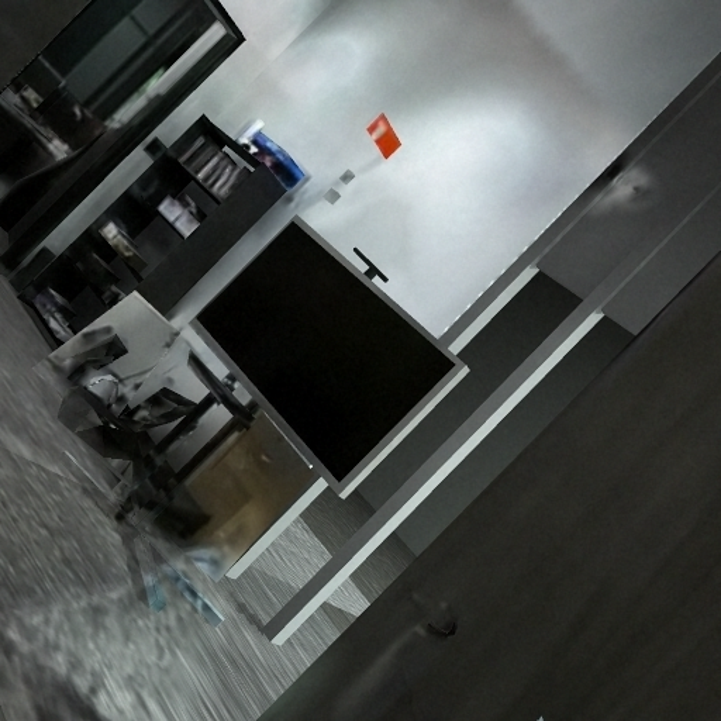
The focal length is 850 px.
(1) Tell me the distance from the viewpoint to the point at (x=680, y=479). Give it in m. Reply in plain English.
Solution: I'd estimate 1.24 m.
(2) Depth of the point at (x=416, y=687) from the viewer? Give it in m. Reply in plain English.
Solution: 1.27 m or so.
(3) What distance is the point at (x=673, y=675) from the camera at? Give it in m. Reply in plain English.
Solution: 1.13 m or so.
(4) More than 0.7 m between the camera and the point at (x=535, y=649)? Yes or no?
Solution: Yes.
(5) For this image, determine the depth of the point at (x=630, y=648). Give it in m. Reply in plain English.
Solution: Roughly 1.17 m from the viewpoint.
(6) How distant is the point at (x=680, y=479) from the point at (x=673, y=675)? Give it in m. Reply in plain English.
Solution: That's roughly 0.27 m.
